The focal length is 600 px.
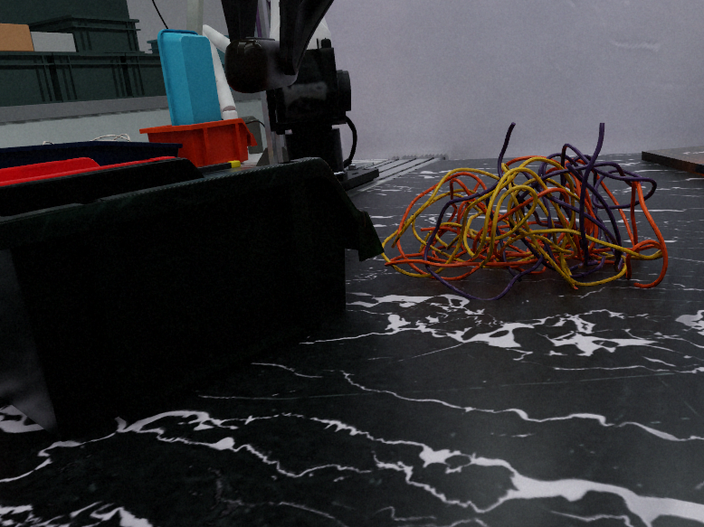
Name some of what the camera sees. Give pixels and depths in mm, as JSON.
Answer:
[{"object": "yellow cable", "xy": [515, 170], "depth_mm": 281}, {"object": "orange cable", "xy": [645, 211], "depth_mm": 281}, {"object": "purple cable", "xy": [616, 230], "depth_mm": 292}, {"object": "black bin", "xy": [171, 318], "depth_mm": 235}]

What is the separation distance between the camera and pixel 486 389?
21.8cm

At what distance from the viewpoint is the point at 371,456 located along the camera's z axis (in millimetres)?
185

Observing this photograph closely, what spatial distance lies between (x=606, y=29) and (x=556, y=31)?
2.54 inches

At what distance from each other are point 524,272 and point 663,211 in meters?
0.203

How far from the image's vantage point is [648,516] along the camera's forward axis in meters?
0.149

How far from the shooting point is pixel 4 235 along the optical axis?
0.179 meters

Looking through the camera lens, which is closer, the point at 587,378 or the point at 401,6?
the point at 587,378

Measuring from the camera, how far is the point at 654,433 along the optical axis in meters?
0.182

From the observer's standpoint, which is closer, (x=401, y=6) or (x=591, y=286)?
(x=591, y=286)

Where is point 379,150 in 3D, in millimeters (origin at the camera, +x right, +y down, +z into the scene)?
(46, -186, 985)

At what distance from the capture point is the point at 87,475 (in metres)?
0.191

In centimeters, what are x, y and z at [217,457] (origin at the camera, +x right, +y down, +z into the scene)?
(-4.3, 6.2, 19.3)

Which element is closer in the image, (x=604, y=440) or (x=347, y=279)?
(x=604, y=440)

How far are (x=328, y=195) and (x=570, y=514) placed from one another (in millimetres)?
181

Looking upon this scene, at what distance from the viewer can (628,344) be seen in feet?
0.790

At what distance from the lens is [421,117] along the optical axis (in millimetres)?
936

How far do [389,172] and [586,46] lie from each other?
311 millimetres
